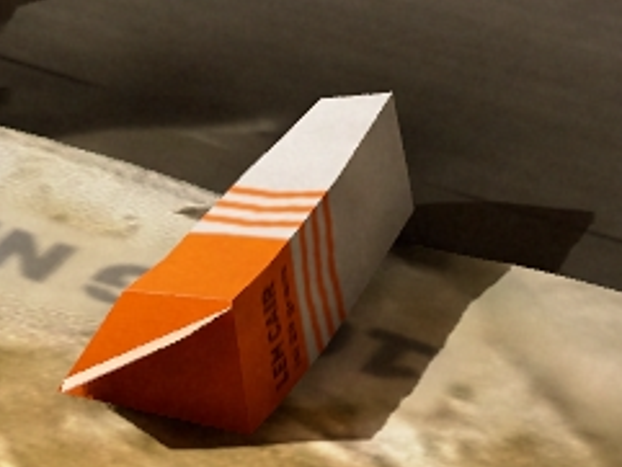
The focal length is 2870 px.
**Question:** Work out how far pixel (460, 112) is from the camera's viewpoint. Answer in cm.
**Answer:** 72.2

**Question:** What is the depth value of pixel (86, 248) in cm?
**Answer:** 64.4

**Question:** Of pixel (112, 455) and pixel (83, 145), which has the smaller depth?
**Answer:** pixel (112, 455)

